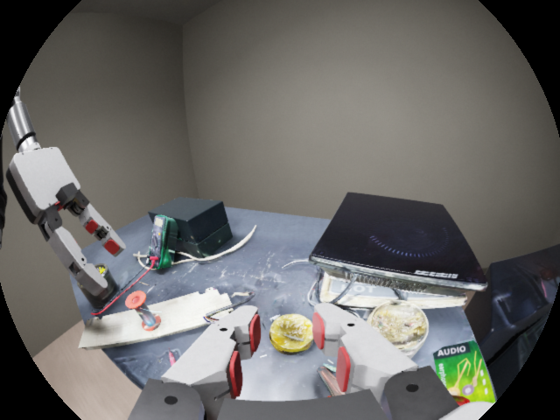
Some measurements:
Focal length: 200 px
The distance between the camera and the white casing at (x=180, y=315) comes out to 310 mm.
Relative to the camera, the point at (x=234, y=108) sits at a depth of 1632 mm.
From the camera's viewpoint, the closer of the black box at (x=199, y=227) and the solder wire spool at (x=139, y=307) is the solder wire spool.
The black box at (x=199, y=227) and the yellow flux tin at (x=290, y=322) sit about 327 mm from each other.
